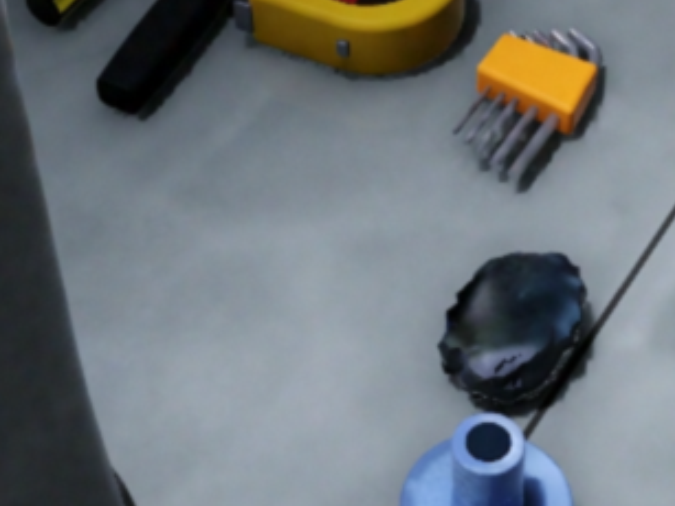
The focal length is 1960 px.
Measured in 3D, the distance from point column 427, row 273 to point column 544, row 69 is 7.7cm.
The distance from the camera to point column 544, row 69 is 58.8cm.
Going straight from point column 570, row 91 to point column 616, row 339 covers 8.3cm.
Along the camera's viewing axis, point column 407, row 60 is 60.3cm out.
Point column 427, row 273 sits 55.9cm from the camera.
